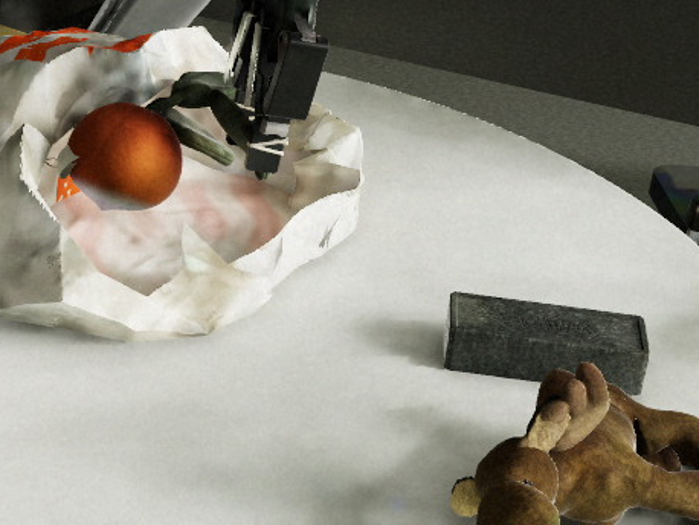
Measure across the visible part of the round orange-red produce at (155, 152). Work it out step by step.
Real size: about 6.6 cm
Opposite edges: (130, 102), (173, 189)
Apparent size = sqrt((173 - 130)^2 + (189 - 102)^2) = 97 px
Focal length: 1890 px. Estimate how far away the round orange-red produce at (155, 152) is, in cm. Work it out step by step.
Distance from the camera = focal length * real size / apparent size = 1890 * 6.6 / 97 = 128.6 cm
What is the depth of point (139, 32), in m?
2.987
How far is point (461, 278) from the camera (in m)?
1.308
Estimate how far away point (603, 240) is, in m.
1.377
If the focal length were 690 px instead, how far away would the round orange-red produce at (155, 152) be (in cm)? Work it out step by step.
Distance from the camera = focal length * real size / apparent size = 690 * 6.6 / 97 = 46.9 cm
